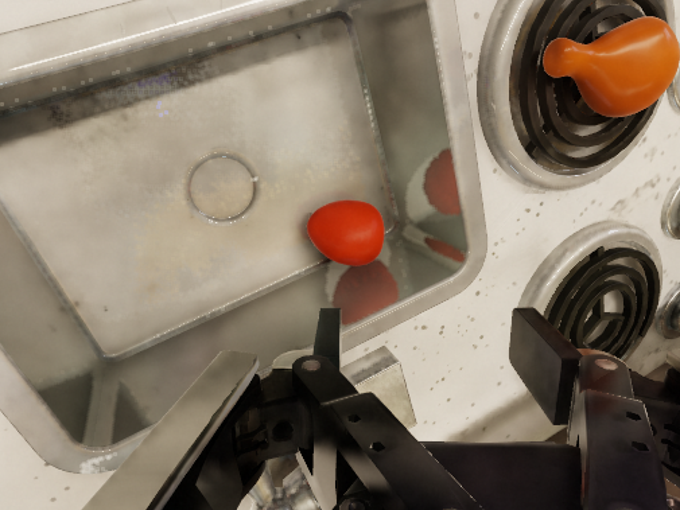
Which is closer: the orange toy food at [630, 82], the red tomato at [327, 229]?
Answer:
orange toy food
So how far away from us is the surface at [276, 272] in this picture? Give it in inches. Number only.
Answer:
11.8
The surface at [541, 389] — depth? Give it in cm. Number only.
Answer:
13.6
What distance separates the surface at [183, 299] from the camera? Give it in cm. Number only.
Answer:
28.1
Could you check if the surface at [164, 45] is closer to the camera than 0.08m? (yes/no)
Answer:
no
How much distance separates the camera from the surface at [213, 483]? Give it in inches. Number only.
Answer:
3.6
